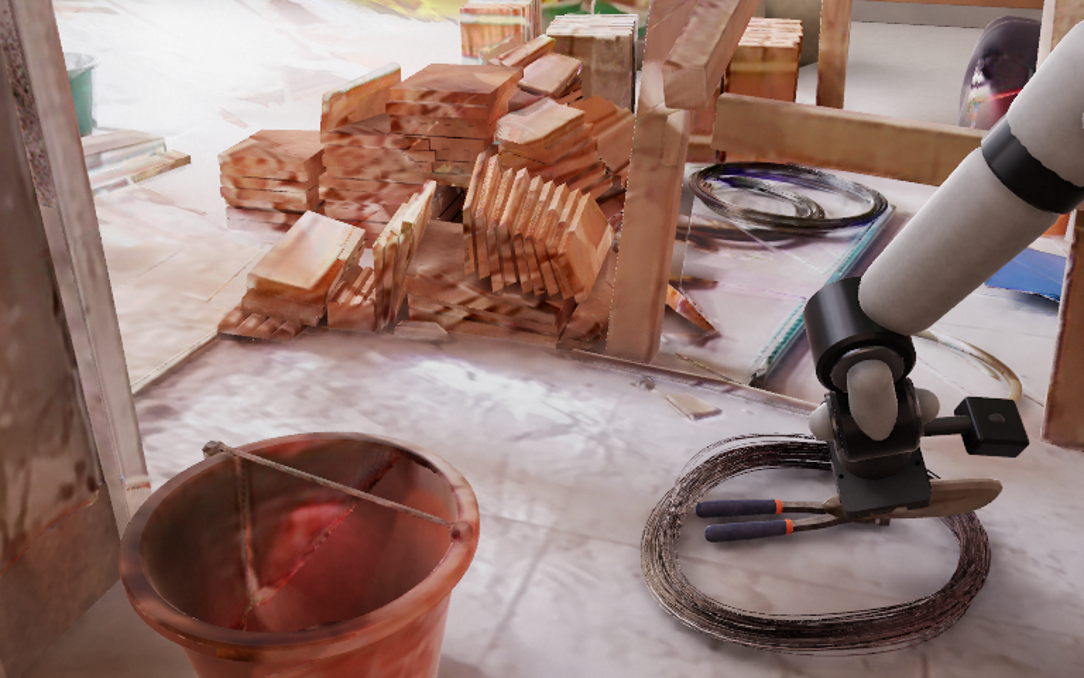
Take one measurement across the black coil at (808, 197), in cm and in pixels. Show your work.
Actual size ≈ 33.6 cm
Opposite edges: (690, 188), (887, 204)
Apparent size = √((887 − 690)² + (204 − 188)²) = 198 px
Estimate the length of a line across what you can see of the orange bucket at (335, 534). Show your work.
Actual size ≈ 23.1 cm
Opposite edges: (118, 554), (473, 554)
Apparent size = 473 − 118 = 355 px
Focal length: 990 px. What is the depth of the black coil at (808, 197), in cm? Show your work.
Distance from the camera = focal length × actual size ÷ apparent size = 990 × 33.6 ÷ 198 = 168.0 cm
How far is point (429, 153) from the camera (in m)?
1.479
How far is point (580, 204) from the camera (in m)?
1.362
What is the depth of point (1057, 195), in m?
0.536
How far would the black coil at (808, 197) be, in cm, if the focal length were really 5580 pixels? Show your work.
Distance from the camera = focal length × actual size ÷ apparent size = 5580 × 33.6 ÷ 198 = 946.9 cm
